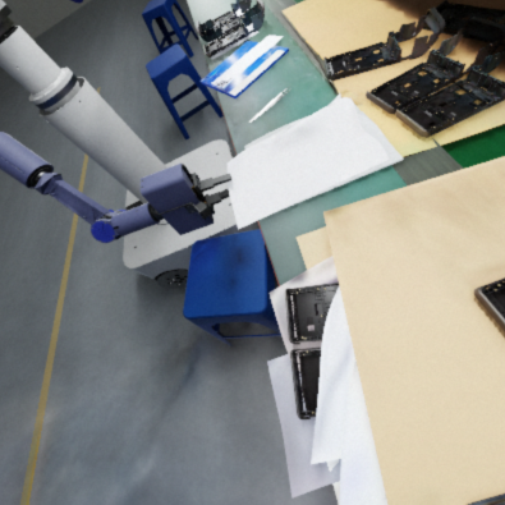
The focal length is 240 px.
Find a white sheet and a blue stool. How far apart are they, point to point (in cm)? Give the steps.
White sheet: at (272, 164), depth ≈ 47.3 cm
Blue stool: at (212, 293), depth ≈ 72.0 cm
Gap across the image ≈ 34.1 cm
Depth gap = 72.0 - 47.3 = 24.7 cm
Total distance = √(gap across the image² + depth gap²) = √(34.1² + 24.7²) = 42.1 cm
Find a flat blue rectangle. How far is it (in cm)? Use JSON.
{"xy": [258, 69], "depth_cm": 66.7}
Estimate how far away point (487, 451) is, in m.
0.199
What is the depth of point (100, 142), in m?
0.731
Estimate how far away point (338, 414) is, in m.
0.265
